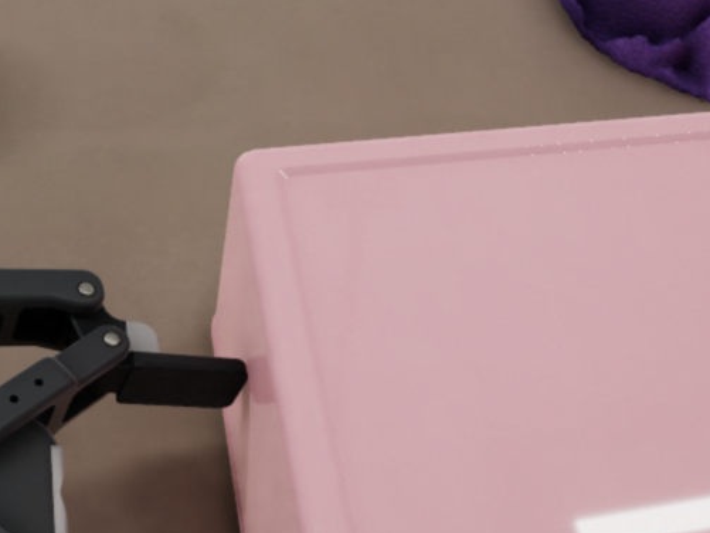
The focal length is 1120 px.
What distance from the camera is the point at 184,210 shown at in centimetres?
48.0

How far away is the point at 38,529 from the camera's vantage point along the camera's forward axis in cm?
29.8

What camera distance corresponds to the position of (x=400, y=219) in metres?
0.35

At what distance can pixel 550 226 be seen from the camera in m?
0.35

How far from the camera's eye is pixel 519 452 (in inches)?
11.99

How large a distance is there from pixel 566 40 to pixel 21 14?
26.2 cm

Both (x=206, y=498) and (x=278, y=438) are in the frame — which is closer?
(x=278, y=438)

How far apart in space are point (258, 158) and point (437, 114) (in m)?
0.18

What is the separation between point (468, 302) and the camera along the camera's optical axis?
0.33m

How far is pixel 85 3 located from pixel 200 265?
0.548 feet

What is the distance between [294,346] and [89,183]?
20.0 centimetres

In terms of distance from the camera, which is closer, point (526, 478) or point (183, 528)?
point (526, 478)

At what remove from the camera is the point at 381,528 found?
288 mm

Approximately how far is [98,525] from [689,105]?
1.111ft

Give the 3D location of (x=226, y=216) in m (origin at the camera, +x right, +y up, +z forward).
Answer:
(-0.054, 0.021, 0.480)

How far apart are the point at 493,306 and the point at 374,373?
0.04 meters

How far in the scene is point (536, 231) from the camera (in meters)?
0.35

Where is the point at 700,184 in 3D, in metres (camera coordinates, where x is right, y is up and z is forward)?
(0.115, 0.027, 0.371)

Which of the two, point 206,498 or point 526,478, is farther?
point 206,498

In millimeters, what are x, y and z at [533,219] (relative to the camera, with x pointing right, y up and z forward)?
(57, 15, 356)

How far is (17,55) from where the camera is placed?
1.733 ft

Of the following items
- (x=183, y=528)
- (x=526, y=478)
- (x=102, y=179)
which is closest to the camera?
(x=526, y=478)

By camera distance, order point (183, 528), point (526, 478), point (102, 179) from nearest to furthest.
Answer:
point (526, 478) < point (183, 528) < point (102, 179)
